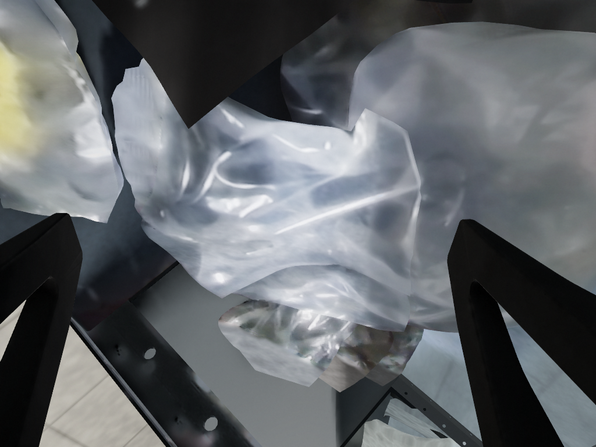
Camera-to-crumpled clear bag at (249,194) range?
The depth is 233 mm.
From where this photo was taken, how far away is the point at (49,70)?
169 mm.
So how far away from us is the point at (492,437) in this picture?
It's about 102 mm away.
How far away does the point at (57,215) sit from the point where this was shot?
Maybe 109 mm.
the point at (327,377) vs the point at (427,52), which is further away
Looks like the point at (327,377).
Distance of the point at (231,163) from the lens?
Roughly 217 mm.
